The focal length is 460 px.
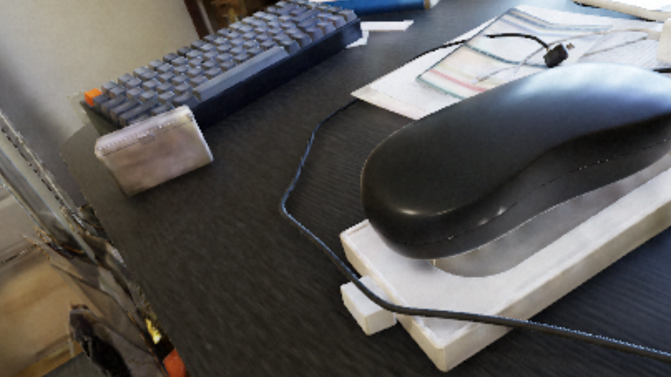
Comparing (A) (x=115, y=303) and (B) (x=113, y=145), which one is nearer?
(B) (x=113, y=145)

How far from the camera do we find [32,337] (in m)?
1.189

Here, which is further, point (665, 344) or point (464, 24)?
point (464, 24)

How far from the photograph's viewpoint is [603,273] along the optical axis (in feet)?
0.672

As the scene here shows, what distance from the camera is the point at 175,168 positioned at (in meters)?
0.389

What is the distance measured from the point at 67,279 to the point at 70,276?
4.0 centimetres

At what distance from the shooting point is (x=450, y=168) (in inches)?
7.96

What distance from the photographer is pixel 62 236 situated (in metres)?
1.154

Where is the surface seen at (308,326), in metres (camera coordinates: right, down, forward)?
(-0.013, 0.069, 0.222)

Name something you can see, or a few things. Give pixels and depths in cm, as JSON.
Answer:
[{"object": "black rounded block", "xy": [480, 196], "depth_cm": 19.1}, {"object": "small box", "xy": [156, 145], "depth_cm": 37.6}, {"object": "blue grey keyboard", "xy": [206, 90], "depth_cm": 46.3}]

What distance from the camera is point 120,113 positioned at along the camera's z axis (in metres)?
0.448

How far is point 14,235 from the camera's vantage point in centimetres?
109.2

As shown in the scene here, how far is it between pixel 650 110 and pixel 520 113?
56 mm

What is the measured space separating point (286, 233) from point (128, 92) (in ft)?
0.940

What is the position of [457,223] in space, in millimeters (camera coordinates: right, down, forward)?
(52, 15, 192)

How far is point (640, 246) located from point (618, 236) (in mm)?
25

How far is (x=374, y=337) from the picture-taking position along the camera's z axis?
0.207 metres

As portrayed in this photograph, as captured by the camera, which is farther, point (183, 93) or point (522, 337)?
point (183, 93)
